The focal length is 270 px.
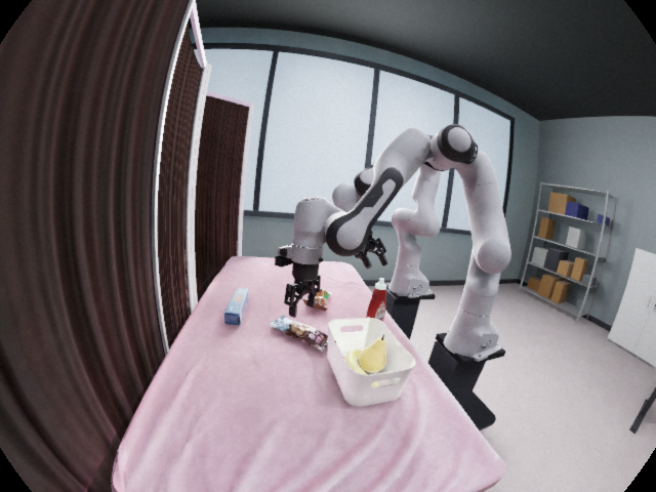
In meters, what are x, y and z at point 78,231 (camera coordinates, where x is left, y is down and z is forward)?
(0.418, -0.025, 0.305)

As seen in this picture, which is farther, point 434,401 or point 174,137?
point 174,137

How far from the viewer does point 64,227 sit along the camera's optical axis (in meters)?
0.271

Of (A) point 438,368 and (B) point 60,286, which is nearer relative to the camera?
(B) point 60,286

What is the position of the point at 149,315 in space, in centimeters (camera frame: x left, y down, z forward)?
(42.9, 16.6, 52.2)

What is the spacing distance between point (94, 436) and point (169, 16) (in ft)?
2.965

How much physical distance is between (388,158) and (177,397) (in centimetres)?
77.2

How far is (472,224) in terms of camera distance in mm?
680

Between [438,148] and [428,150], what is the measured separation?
0.128 feet

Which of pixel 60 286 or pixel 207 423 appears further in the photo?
pixel 207 423

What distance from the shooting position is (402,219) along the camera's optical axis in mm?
1163

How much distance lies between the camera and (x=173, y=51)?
1.385 ft

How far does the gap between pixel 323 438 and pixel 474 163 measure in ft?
2.505

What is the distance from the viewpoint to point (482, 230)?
637 mm

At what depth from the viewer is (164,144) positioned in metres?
0.607

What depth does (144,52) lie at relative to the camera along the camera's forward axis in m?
0.339

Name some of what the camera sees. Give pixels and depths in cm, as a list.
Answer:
- blue cookie box [233,318]: 79.0 cm
- yellow pear [369,354]: 62.6 cm
- red ketchup bottle [375,308]: 87.0 cm

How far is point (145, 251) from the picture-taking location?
0.499 meters
